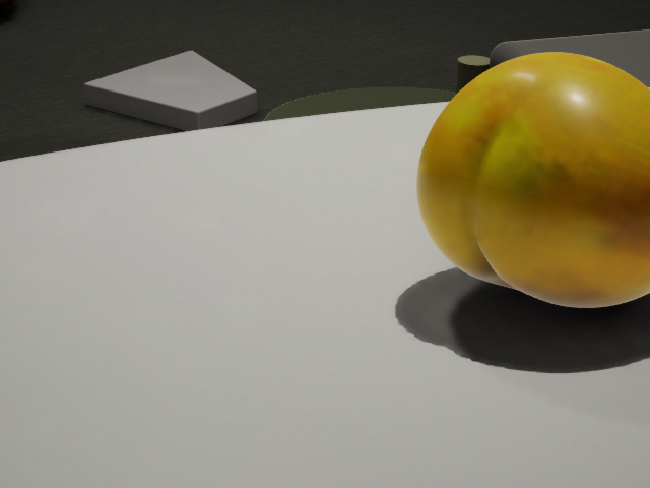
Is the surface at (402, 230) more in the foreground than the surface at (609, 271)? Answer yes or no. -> no
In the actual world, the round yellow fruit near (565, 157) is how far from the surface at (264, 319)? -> 7.7 cm
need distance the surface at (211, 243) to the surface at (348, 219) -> 3.8 cm
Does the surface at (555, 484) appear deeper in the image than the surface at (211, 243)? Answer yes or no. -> no
